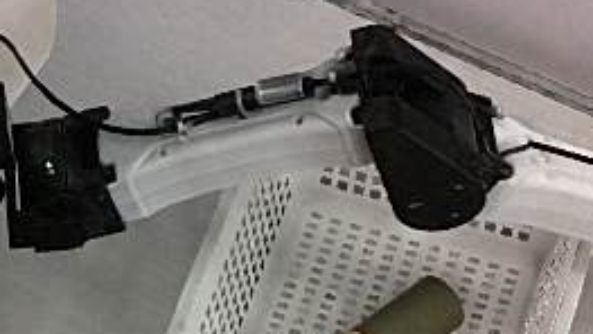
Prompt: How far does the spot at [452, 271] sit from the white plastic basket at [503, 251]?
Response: 0.04 metres

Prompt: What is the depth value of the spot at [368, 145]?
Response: 2.36 metres

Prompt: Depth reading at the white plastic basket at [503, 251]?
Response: 2.71 metres

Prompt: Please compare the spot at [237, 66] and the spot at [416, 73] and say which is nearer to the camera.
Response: The spot at [416, 73]

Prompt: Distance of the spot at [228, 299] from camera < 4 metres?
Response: Yes

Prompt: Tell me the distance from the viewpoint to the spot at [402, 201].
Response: 2.41 metres

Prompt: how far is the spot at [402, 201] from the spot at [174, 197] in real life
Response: 0.15 metres

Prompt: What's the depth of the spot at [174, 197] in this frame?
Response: 2.41 metres

